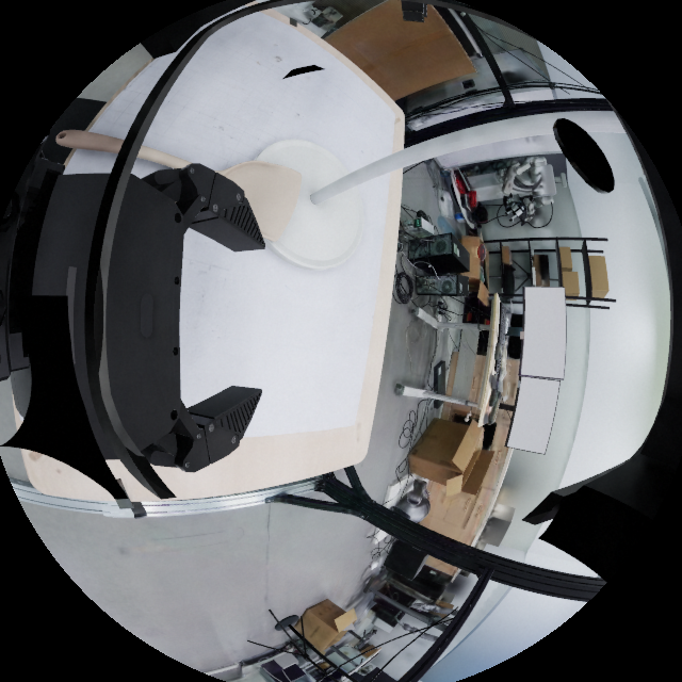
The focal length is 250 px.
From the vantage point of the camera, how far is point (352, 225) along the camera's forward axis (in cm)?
36.7

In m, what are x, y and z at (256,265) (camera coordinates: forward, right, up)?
(0.276, -0.102, 0.090)

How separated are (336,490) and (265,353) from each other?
1153mm

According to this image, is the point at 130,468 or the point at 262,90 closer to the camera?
the point at 130,468

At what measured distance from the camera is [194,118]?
0.587 ft

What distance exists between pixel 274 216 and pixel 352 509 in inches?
48.38

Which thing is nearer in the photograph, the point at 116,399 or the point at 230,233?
the point at 116,399

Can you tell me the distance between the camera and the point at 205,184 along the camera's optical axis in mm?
92

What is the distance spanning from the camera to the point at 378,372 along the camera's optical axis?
0.496m

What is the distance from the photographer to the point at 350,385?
0.409 metres

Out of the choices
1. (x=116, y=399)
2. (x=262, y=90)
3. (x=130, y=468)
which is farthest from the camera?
(x=262, y=90)

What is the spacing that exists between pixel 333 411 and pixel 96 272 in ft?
1.299

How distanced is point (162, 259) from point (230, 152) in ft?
0.910

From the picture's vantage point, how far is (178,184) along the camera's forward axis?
0.255 ft

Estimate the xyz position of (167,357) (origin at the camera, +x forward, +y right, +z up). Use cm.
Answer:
(6.8, -5.7, -0.5)

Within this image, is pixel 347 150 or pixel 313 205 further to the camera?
pixel 347 150

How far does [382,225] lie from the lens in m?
0.437

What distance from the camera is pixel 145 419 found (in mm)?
56

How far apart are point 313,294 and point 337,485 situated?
1.178m

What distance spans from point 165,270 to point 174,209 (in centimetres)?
2.2

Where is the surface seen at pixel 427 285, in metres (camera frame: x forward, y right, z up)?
(1.632, 0.607, 0.391)

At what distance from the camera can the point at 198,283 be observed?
0.230m

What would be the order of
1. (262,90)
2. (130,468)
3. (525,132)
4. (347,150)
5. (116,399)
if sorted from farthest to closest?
(347,150) → (262,90) → (525,132) → (116,399) → (130,468)
